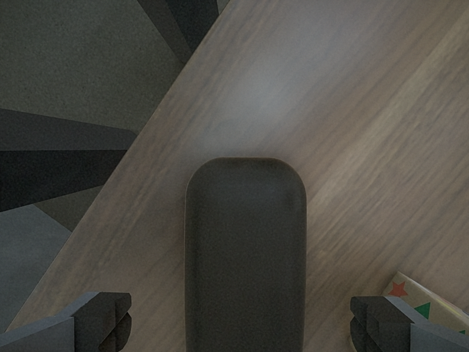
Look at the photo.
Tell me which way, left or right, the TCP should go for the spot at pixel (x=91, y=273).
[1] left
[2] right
[1]
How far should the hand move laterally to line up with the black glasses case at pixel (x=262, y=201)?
right 0.4 inches
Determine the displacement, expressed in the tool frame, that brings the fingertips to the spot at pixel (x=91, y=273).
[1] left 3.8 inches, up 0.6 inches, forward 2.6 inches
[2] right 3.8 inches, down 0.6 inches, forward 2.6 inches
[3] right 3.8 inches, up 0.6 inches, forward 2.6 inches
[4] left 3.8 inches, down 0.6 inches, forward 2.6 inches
[4]
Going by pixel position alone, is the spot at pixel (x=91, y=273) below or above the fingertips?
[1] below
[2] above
[2]
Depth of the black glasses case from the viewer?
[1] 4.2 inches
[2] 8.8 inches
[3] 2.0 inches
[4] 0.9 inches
[1]
